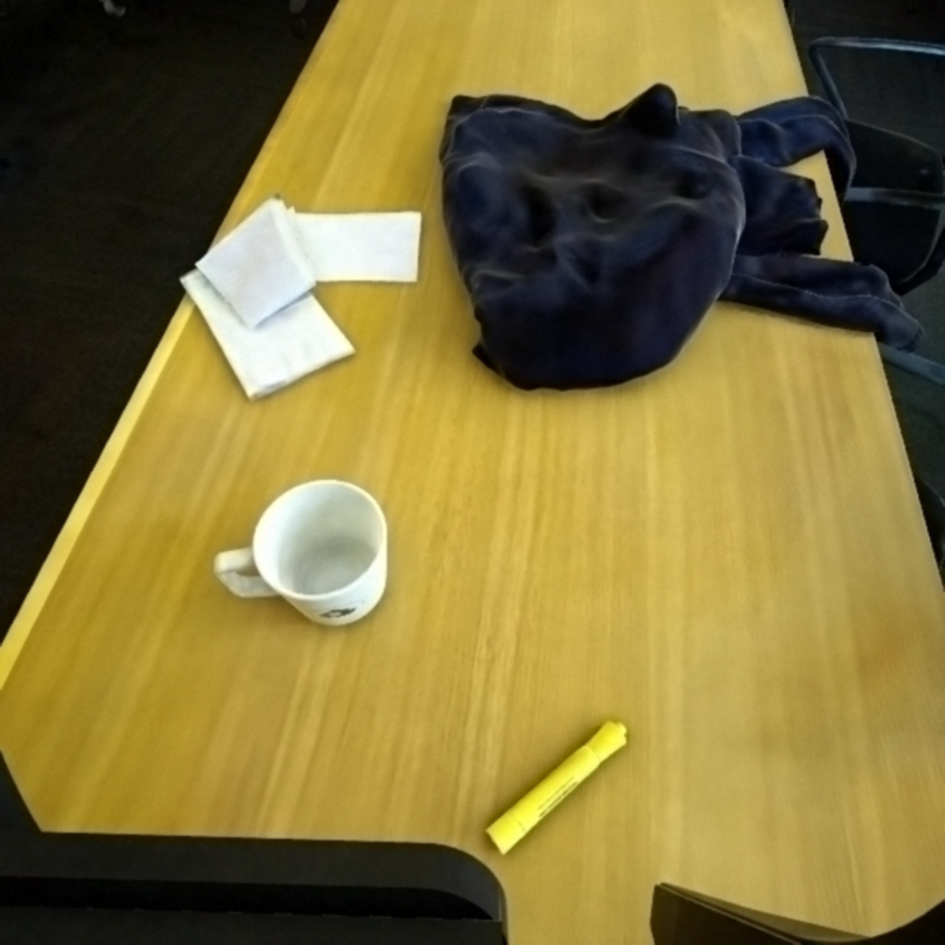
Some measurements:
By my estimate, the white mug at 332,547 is 54.1 cm from the camera.
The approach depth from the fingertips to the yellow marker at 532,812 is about 24.6 cm.
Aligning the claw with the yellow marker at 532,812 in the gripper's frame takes 3.5 cm right and 20.9 cm down.
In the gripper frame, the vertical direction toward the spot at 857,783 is down.
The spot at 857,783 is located 44.2 cm from the end effector's fingertips.
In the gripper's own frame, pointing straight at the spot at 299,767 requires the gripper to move down.
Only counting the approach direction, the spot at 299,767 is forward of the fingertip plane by 27.7 cm.
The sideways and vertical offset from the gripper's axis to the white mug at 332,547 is 12.6 cm left and 7.7 cm down.
